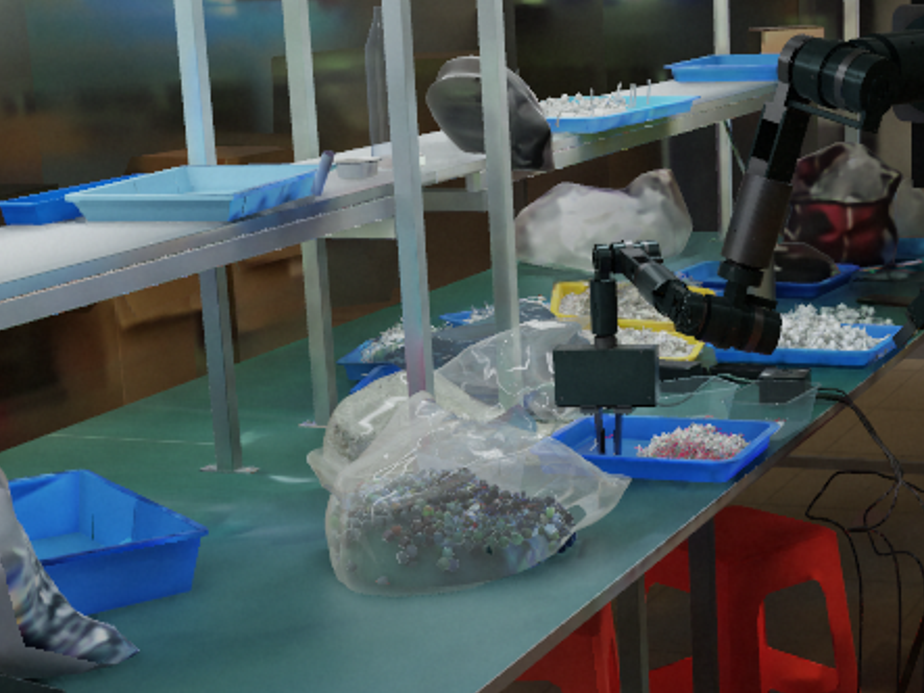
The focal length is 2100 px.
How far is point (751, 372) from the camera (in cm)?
362.7
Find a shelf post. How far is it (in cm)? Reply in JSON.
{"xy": [403, 149], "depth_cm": 292.2}
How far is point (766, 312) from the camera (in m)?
2.757
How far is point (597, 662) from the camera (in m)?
3.226
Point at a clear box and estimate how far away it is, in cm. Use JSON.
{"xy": [760, 397], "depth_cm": 336.1}
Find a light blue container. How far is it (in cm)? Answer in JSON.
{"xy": [211, 201], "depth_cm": 256.3}
